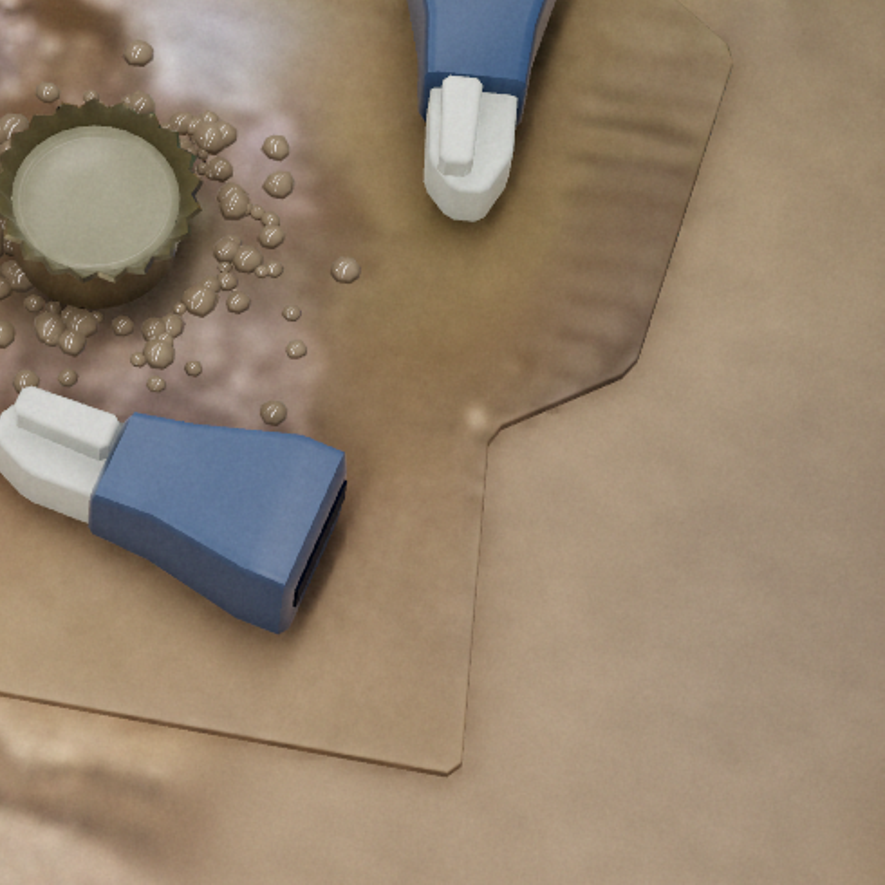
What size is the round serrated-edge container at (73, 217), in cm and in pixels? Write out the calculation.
Real size ≈ 3.1 cm
Edges: (10, 244), (192, 153)
Size in the image = √((192 - 10)² + (244 - 153)²) = 203 px
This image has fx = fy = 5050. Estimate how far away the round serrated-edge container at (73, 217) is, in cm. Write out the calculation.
Depth = focal length · real size / size in the image = 5050 · 3.1 / 203 = 77.1 cm
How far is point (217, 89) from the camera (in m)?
0.768
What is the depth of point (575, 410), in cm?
74.4
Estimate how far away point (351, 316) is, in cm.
74.9
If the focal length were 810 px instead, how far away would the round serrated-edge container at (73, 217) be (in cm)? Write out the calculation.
Depth = focal length · real size / size in the image = 810 · 3.1 / 203 = 12.4 cm
